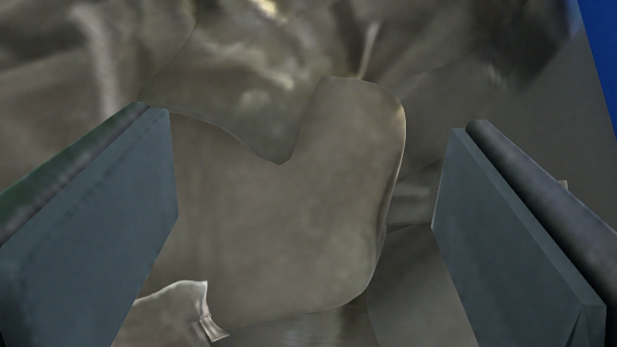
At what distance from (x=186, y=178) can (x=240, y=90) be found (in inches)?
2.85

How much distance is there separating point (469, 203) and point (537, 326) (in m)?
0.023

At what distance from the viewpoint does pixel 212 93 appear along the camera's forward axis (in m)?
0.237

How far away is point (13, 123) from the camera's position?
0.796ft

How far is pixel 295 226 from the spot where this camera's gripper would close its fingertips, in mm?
185

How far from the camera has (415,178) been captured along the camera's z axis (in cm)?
29.3

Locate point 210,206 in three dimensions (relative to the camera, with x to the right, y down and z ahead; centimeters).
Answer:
(-6.0, 2.0, 27.4)

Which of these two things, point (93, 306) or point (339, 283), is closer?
point (93, 306)

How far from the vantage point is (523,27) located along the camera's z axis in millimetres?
281

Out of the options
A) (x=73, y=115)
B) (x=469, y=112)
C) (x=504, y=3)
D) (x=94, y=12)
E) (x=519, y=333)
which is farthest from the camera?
(x=469, y=112)

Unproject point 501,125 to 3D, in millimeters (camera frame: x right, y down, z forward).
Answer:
(125, -31, 289)

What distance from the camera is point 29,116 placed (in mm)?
241

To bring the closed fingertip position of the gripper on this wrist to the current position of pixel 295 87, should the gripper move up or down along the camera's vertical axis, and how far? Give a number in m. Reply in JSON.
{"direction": "up", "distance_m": 0.047}

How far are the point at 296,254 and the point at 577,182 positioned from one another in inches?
7.62

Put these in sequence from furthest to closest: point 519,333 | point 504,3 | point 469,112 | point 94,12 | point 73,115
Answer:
point 469,112, point 504,3, point 73,115, point 94,12, point 519,333

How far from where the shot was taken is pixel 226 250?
11.04 inches

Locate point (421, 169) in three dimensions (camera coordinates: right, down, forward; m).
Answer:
(0.075, -0.003, 0.294)

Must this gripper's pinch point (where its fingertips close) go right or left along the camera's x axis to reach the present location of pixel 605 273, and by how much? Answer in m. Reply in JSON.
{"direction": "right", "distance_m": 0.027}

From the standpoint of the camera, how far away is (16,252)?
3.9 cm

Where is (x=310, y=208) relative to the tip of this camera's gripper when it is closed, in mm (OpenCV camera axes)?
(2, 20, 175)

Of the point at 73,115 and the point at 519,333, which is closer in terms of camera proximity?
the point at 519,333

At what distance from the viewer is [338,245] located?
25.8cm

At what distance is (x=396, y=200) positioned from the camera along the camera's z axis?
0.954 feet

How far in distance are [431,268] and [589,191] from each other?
0.398ft

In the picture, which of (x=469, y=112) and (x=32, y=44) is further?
(x=469, y=112)

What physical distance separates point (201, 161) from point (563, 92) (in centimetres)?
23.5
